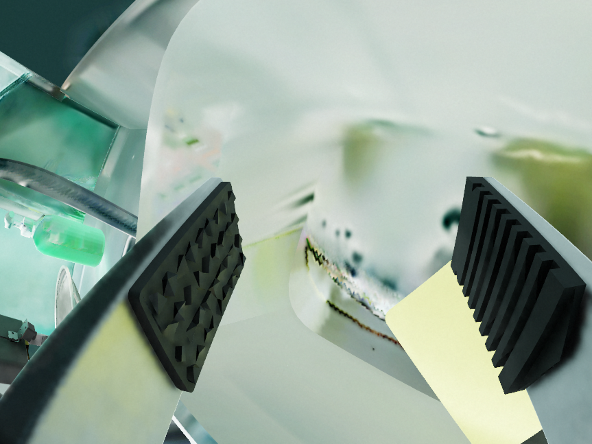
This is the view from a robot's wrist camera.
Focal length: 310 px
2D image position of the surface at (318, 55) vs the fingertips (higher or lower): Higher.
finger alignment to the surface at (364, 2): 0.5 centimetres to the right / 5.6 centimetres up.
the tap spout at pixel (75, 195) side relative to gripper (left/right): Left.
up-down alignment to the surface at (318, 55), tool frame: 3.9 centimetres up.
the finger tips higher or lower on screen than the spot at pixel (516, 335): Higher.
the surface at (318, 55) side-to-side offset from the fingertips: 1.4 centimetres to the left.
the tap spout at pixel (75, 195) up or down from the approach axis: Down.
